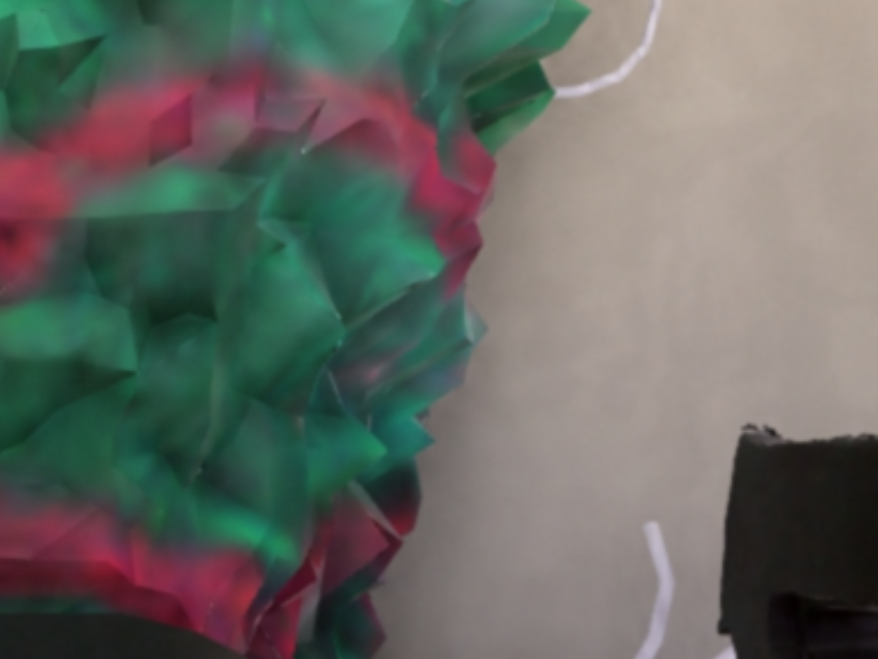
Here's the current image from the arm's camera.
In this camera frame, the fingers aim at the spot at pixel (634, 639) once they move down.
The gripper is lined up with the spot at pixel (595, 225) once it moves 4.2 cm to the right and 0.8 cm up.
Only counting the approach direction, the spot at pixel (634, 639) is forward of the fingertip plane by 3.3 cm.
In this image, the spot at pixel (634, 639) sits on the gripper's right.
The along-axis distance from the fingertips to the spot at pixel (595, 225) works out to 5.6 cm.
